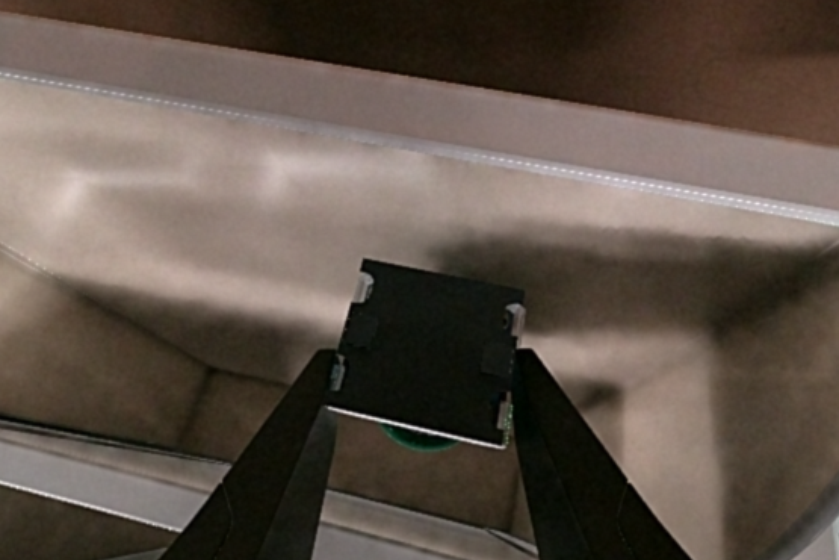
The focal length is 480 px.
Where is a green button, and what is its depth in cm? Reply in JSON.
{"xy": [408, 339], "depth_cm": 8.9}
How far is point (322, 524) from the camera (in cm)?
14.5
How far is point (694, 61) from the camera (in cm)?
14.8
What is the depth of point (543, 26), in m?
0.151
